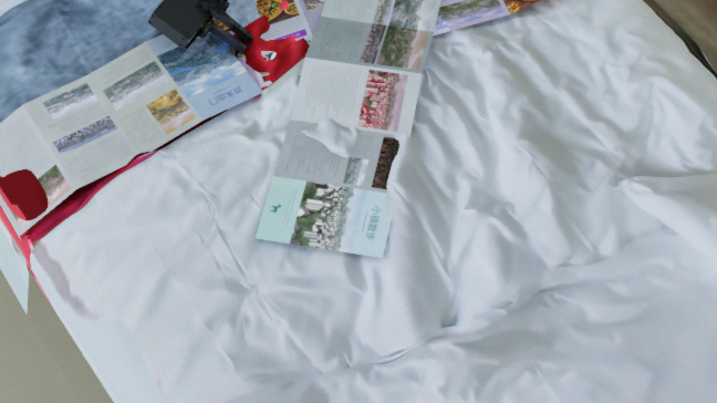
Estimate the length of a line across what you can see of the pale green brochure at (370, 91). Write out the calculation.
True size ~ 22.0 cm
Edge pixels: (301, 75), (417, 102)
Size in the image = sqrt((417 - 301)**2 + (102 - 75)**2) = 119 px
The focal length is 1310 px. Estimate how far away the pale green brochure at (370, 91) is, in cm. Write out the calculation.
Depth = focal length * true size / size in the image = 1310 * 22.0 / 119 = 242.2 cm
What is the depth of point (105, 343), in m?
2.133
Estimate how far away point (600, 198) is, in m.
2.286
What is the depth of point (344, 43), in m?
2.460
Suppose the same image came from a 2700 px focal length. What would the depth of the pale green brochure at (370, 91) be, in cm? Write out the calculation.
Depth = focal length * true size / size in the image = 2700 * 22.0 / 119 = 499.2 cm
